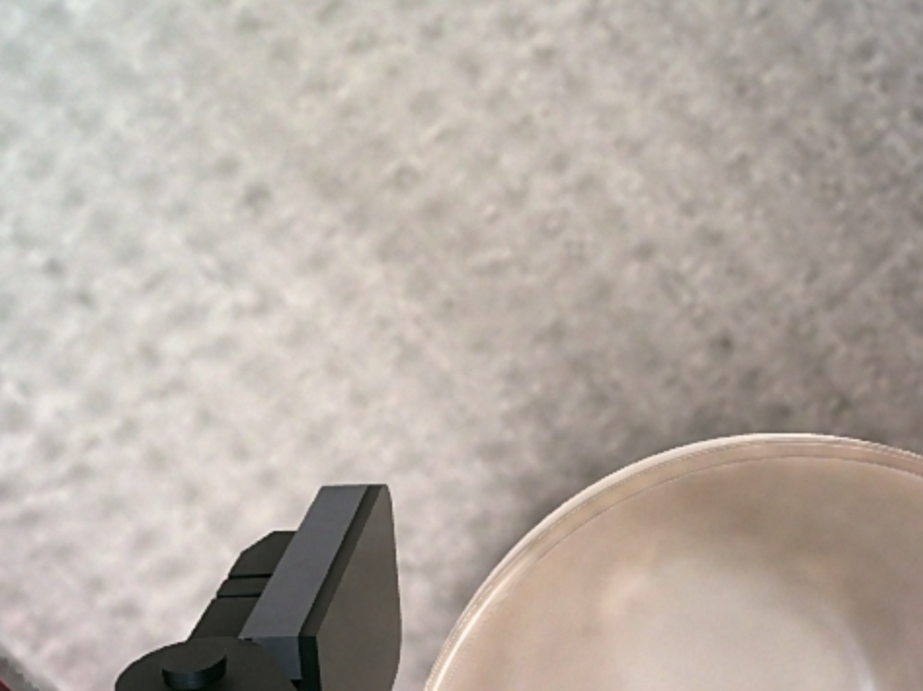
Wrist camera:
What is the up/down distance the TCP must travel in the tool frame to align with pixel 808,598? Round it.
=> down: 5 cm
In the tool frame, what's the up-or-down component of the offset to pixel 0,137 from the tool axis? Round it.
=> up: 3 cm
From the fingertips, how far forward (along the gripper axis) is pixel 0,137? Round it.
=> 11 cm
Along the tool's pointing axis, how far past the tip is pixel 808,598? Round it.
=> 9 cm
Lateral shift needed to align the end effector with pixel 808,598? Round it.
=> right: 3 cm
